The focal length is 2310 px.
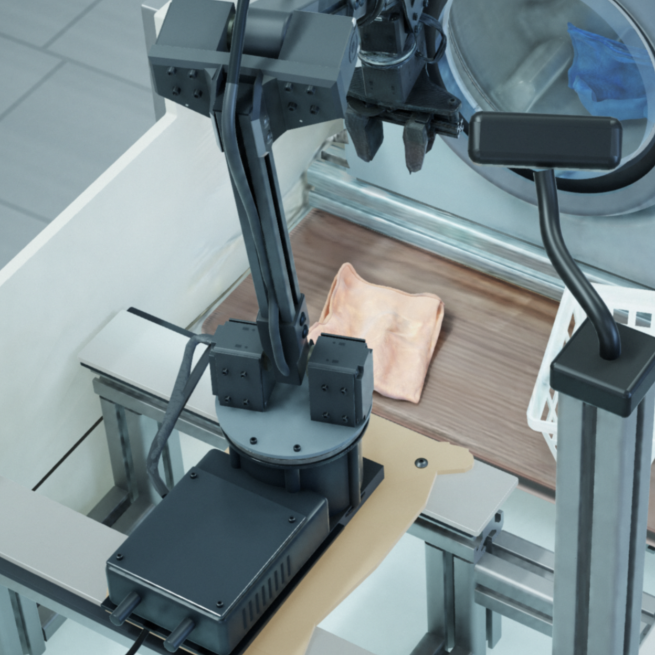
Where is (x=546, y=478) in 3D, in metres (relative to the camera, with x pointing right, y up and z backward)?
(0.155, -0.107, -1.641)

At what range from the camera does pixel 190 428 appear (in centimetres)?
162.8

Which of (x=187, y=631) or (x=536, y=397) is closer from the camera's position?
(x=187, y=631)

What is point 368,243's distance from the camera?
182.9 cm

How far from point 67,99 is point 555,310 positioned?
174.3cm

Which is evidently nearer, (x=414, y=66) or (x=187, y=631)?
(x=187, y=631)

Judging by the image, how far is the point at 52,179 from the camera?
3.256 metres

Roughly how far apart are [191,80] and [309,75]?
0.221 ft

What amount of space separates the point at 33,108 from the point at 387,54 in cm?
191.7

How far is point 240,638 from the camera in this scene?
1.403 m

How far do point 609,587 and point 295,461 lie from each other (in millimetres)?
246

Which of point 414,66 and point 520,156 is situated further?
point 414,66

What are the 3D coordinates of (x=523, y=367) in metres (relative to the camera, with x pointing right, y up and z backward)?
(0.146, -0.030, -1.722)

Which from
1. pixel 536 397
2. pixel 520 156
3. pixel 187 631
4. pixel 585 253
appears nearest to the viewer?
pixel 520 156

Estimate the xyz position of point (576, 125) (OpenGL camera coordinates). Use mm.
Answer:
(129, 105, -1199)

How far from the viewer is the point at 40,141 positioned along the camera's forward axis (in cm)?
331.9

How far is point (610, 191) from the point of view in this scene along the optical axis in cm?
165.8

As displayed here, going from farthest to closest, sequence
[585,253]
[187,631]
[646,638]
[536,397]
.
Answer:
[585,253]
[536,397]
[646,638]
[187,631]

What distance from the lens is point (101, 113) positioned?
335.7 cm

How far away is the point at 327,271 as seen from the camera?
71.21 inches

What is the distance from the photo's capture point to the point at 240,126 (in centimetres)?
123.3

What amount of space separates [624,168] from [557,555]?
45.3 cm

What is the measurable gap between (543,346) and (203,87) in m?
0.566
